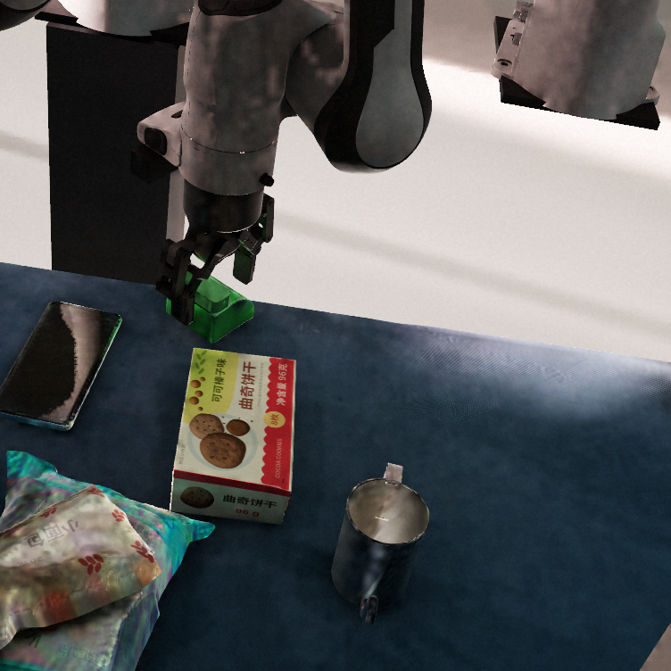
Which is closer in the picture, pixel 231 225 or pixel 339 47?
pixel 339 47

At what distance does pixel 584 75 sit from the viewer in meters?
1.070

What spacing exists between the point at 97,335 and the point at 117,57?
30.5 cm

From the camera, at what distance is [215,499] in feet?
2.820

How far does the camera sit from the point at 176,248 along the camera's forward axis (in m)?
0.952

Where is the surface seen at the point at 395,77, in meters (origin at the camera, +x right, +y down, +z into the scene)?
(0.048, -0.205, 0.820)

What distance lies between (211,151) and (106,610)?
393 millimetres

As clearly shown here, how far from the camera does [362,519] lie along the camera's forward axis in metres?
0.851

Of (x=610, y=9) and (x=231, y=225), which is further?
(x=610, y=9)

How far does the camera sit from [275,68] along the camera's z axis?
856 mm

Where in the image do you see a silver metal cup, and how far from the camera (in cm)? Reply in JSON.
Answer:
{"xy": [393, 540], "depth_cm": 86.1}

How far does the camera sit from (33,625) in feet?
2.274

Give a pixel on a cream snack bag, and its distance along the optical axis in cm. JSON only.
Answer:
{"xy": [86, 550], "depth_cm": 71.8}

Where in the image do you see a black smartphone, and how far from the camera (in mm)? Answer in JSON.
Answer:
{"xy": [65, 336], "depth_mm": 998}

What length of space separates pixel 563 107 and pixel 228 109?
1.319ft

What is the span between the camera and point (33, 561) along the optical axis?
0.706 m

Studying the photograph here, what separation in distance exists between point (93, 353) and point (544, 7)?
1.902ft

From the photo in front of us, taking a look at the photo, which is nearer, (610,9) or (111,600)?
(111,600)

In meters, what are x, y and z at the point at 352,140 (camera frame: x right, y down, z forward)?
(0.013, -0.158, 0.838)

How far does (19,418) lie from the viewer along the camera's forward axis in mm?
916
